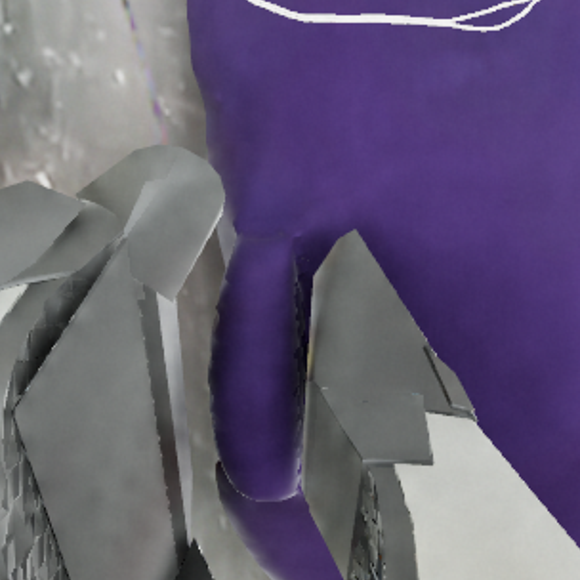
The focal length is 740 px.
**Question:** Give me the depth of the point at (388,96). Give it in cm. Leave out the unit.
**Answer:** 9.1

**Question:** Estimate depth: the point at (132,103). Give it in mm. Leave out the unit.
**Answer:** 111

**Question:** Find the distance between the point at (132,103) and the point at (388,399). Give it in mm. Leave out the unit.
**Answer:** 65

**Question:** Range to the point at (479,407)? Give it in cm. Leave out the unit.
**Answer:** 10.2

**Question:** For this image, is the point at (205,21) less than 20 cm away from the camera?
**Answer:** yes

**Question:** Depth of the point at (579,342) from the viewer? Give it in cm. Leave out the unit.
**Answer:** 9.8

